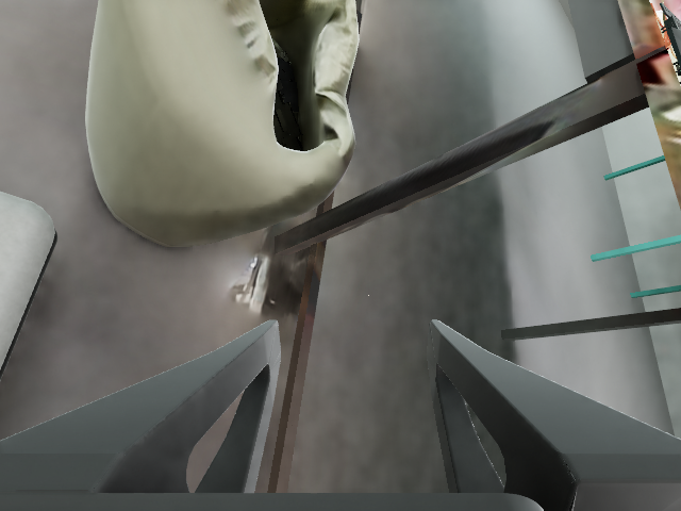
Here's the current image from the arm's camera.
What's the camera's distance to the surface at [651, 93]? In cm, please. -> 34.7 cm.
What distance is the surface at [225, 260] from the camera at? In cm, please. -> 81.3 cm.
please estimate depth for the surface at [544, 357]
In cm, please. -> 176.0 cm.
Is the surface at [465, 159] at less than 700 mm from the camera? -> Yes.
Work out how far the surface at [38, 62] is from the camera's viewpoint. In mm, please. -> 680 mm.
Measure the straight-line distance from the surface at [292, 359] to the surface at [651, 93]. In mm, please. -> 628 mm.
